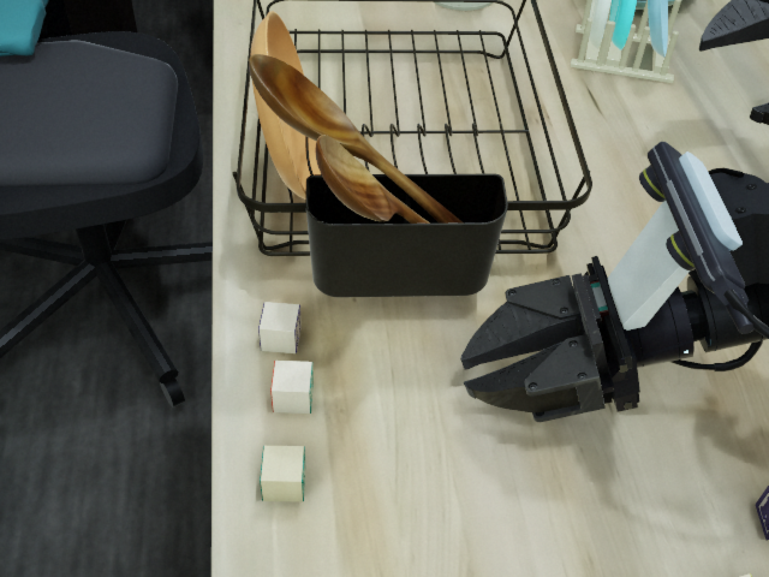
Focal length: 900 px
[request] how wide is the letter block seen at column 285, row 379, more than 51 millimetres?
(A) Yes
(B) No
[reply] B
[request] Out of the black wire dish rack seen at column 568, row 206 and the light blue plate seen at column 654, row 7, which is closer in?
(A) the black wire dish rack
(B) the light blue plate
[reply] A
[request] Of the two, the letter block seen at column 285, row 379 and the plate stand seen at column 594, row 57, which one is farther back?
(A) the letter block
(B) the plate stand
[reply] B
